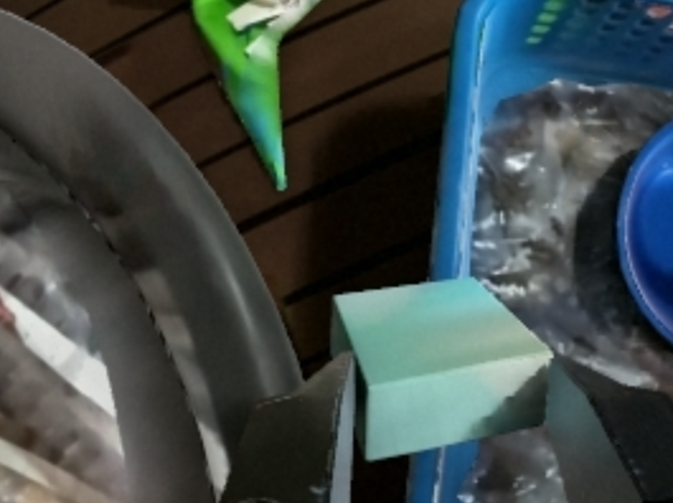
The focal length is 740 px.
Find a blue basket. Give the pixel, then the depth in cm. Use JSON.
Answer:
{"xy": [664, 36], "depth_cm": 41.3}

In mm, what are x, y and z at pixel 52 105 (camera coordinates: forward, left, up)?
(230, 94, 49)

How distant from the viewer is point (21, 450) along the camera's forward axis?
34.4 cm

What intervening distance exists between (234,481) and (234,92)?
45.6cm

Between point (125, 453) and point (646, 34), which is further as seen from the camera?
point (646, 34)

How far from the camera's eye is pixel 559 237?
47.0 centimetres

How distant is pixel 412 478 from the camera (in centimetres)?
37.1

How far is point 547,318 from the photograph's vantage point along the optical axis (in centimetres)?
46.9

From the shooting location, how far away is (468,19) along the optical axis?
0.378 m

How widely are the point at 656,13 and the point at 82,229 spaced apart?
1.104 feet

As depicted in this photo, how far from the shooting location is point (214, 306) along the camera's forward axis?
0.222 meters

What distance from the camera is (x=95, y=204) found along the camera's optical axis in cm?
23.0

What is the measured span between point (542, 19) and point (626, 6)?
5.5 centimetres

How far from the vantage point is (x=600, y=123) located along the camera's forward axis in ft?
1.553

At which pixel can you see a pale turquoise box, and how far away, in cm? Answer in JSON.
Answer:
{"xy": [402, 359], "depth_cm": 12.5}

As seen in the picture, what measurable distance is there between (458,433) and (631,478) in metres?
0.047

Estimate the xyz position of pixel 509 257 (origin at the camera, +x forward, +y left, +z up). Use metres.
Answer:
(0.475, -0.113, -0.003)
